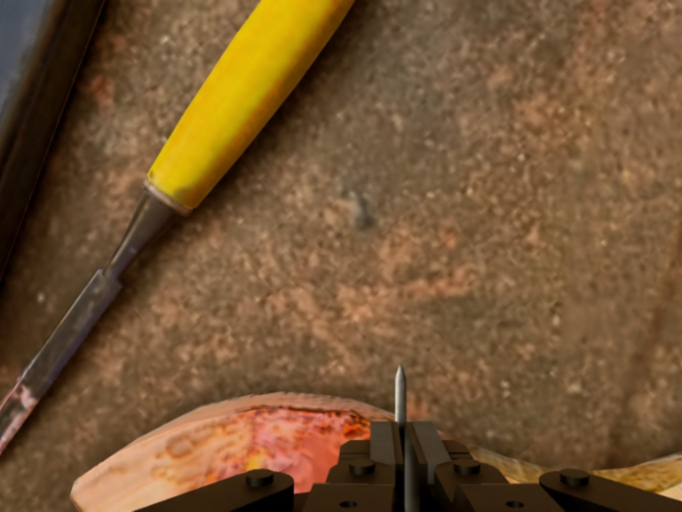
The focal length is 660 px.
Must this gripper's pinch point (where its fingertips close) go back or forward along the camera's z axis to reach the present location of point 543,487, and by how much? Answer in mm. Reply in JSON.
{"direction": "back", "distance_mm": 45}

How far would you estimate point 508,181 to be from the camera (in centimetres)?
25.5

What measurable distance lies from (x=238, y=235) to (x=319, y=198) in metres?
0.035

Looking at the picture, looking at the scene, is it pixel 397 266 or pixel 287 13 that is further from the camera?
pixel 397 266

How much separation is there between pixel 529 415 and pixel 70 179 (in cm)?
20.3

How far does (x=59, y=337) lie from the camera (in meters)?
0.254

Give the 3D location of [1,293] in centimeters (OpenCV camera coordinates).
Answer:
(-13.4, 1.5, 26.4)

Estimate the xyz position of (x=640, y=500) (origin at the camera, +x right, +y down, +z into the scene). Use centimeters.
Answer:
(4.8, 3.9, 10.4)

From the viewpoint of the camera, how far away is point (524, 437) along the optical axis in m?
0.257

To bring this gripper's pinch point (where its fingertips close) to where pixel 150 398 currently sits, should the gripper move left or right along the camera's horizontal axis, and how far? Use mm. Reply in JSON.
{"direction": "left", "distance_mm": 90}

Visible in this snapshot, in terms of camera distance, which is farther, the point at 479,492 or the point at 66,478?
the point at 66,478

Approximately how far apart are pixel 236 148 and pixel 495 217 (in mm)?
102

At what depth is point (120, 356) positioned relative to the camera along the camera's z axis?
263mm

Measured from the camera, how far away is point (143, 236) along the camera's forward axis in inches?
9.68

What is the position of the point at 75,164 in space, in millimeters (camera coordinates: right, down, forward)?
(-104, -36, 262)

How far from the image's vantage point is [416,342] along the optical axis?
0.258m

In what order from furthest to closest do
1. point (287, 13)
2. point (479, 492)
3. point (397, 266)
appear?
point (397, 266) > point (287, 13) > point (479, 492)

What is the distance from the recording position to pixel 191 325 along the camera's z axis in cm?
26.1

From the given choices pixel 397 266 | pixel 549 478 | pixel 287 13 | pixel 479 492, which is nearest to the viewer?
pixel 479 492

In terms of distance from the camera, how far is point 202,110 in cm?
23.5

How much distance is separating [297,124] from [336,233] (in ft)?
0.148

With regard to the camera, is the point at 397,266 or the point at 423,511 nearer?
the point at 423,511

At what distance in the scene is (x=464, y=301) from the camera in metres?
0.257

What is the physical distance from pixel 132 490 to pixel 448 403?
0.398ft

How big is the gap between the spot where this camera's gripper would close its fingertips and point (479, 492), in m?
0.065

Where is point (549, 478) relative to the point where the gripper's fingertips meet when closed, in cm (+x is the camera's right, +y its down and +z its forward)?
(2.2, -1.2, -4.2)

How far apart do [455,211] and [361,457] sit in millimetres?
133
